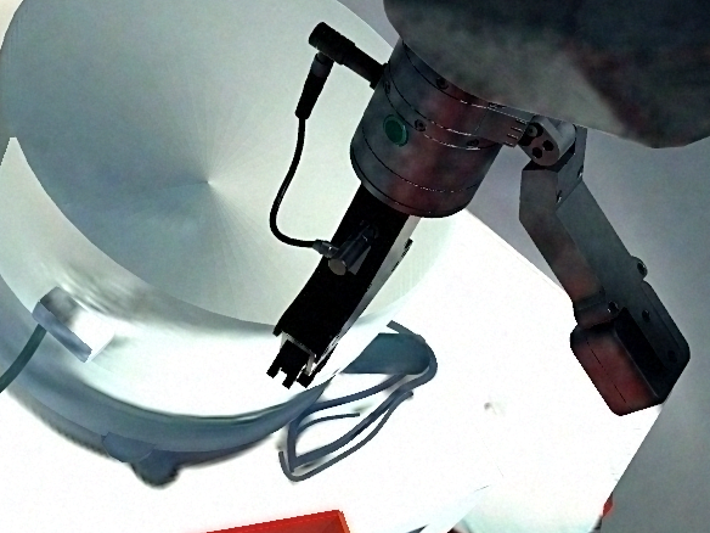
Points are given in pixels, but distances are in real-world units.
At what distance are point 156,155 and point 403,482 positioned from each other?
25.6 centimetres

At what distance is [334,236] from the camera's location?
644 mm

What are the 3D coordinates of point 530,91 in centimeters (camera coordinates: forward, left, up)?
(49.6, -5.8, 5.8)

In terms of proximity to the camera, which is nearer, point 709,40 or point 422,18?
point 709,40

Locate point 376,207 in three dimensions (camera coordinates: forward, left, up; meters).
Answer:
(0.624, -0.009, 0.025)

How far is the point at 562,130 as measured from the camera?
0.575 m

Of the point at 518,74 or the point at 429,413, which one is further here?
the point at 429,413

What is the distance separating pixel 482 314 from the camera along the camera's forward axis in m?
1.478

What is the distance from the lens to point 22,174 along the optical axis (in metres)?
0.755

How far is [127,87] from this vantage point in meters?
0.901

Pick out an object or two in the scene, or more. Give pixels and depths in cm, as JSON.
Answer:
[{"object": "dark looped cable", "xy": [377, 360], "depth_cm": 95.9}]

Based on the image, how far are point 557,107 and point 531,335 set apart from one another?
1.014 meters

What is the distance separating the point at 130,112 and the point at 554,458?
2.210 ft

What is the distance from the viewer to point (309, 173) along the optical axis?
92.5 centimetres

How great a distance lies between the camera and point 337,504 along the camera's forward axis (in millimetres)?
908

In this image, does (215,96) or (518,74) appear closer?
(518,74)

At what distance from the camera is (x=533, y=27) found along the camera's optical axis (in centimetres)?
45.2

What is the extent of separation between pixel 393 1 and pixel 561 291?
104.9 cm
